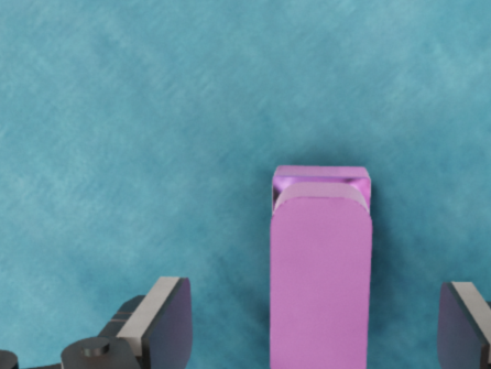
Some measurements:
Input: How far must the arm move sideways so the gripper is aligned with point [203, 258]?
Output: 3.9 centimeters to the left.
Input: Quick one: lateral offset from the jaws to point [175, 130]?
Output: 4.6 centimeters to the left.
Input: I need to line up with point [472, 17]. How far sideways?
Output: 4.8 centimeters to the right.
Input: Along the direction of approach, how far does point [203, 258] lie ahead of the tips?
Output: About 5.4 centimeters.
Input: what's the forward distance to point [472, 17] from the fingertips along the tool axis
Output: About 5.4 centimeters.
Input: how far ahead along the gripper direction is point [175, 130]
Output: About 5.4 centimeters.
